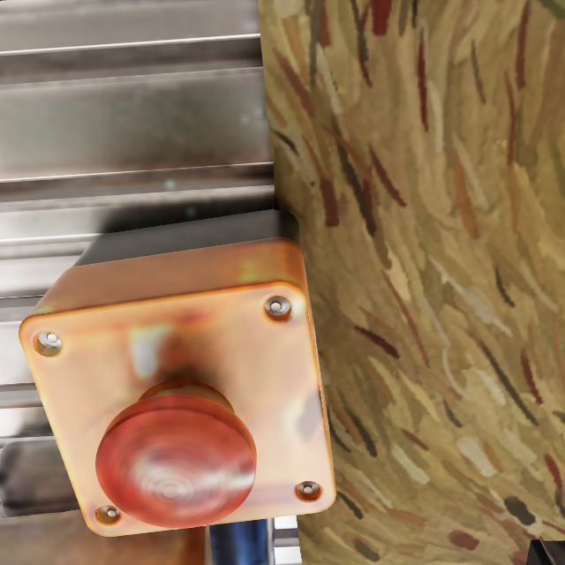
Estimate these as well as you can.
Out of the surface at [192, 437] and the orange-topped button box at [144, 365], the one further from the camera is the orange-topped button box at [144, 365].
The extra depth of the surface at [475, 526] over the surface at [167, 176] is 4.6 cm.
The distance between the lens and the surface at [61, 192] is 22.7 cm.
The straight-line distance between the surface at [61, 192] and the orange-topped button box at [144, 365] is 9.2 cm.
